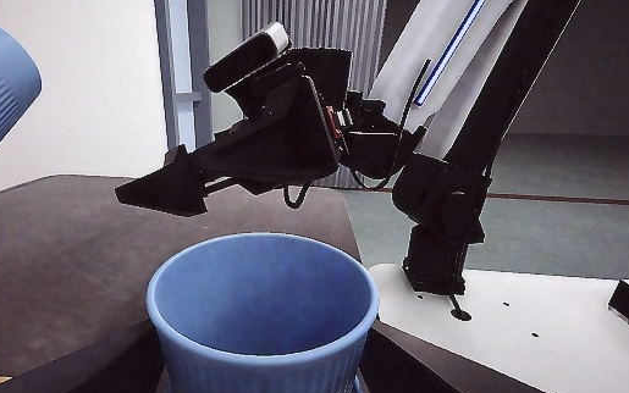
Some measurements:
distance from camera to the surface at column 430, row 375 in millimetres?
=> 86
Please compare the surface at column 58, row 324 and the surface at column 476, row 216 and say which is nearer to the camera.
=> surface at column 58, row 324
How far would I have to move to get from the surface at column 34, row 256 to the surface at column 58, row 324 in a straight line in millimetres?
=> 177
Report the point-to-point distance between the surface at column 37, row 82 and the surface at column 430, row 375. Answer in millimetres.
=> 272
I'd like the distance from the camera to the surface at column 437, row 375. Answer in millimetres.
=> 84
